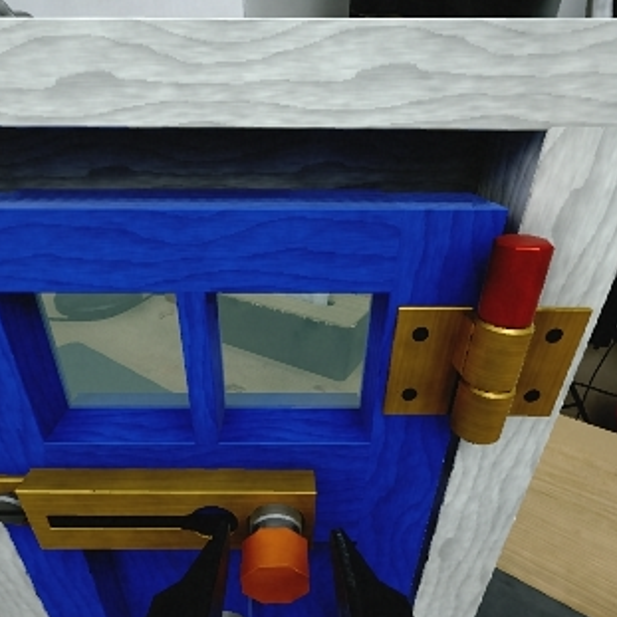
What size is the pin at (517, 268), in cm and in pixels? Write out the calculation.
True span ≈ 2.2 cm
Edge pixels: (505, 327), (525, 234)
Span in the image = √((525 - 505)² + (327 - 234)²) = 95 px
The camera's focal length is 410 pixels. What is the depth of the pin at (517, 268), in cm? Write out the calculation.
Depth = focal length × true span / span in the image = 410 × 2.2 / 95 = 9.5 cm
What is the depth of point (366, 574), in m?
0.103
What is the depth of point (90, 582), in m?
0.172
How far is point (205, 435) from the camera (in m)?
0.134
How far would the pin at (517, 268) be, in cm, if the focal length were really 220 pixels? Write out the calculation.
Depth = focal length × true span / span in the image = 220 × 2.2 / 95 = 5.1 cm
